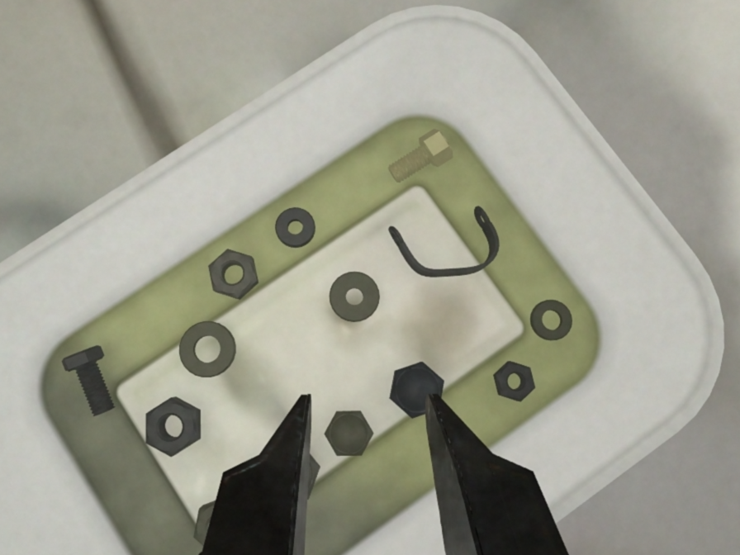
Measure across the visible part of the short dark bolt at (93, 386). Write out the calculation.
True size ≈ 2.0 cm
Opposite edges: (80, 351), (104, 412)
Size in the image = √((104 - 80)² + (412 - 351)²) = 66 px
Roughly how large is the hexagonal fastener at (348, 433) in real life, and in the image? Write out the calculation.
True size ≈ 1.5 cm
Opposite edges: (336, 411), (361, 455)
Size in the image = √((361 - 336)² + (455 - 411)²) = 51 px
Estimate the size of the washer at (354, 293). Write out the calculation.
True size ≈ 1.6 cm
Opposite edges: (354, 271), (354, 322)
Size in the image = 322 - 271 = 51 px
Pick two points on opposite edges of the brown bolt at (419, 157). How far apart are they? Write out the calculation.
True size ≈ 2.0 cm
Opposite edges: (392, 175), (447, 140)
Size in the image = √((447 - 392)² + (175 - 140)²) = 65 px
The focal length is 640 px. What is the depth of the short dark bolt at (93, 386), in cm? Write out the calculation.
Depth = focal length × true size / size in the image = 640 × 2.0 / 66 = 19.4 cm
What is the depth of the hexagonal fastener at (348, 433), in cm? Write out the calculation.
Depth = focal length × true size / size in the image = 640 × 1.5 / 51 = 18.8 cm
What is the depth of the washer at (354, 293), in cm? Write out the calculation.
Depth = focal length × true size / size in the image = 640 × 1.6 / 51 = 20.1 cm
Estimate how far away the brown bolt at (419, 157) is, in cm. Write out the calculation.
Depth = focal length × true size / size in the image = 640 × 2.0 / 65 = 19.7 cm
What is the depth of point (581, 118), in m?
0.164
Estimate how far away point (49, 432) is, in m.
0.194
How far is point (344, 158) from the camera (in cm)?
21.1
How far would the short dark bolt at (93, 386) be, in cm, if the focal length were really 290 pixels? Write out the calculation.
Depth = focal length × true size / size in the image = 290 × 2.0 / 66 = 8.8 cm
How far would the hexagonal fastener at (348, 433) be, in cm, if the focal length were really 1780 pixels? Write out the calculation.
Depth = focal length × true size / size in the image = 1780 × 1.5 / 51 = 52.4 cm
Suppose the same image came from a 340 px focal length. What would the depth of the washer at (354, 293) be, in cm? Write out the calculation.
Depth = focal length × true size / size in the image = 340 × 1.6 / 51 = 10.7 cm
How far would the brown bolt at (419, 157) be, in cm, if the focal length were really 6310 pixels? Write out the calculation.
Depth = focal length × true size / size in the image = 6310 × 2.0 / 65 = 194.2 cm
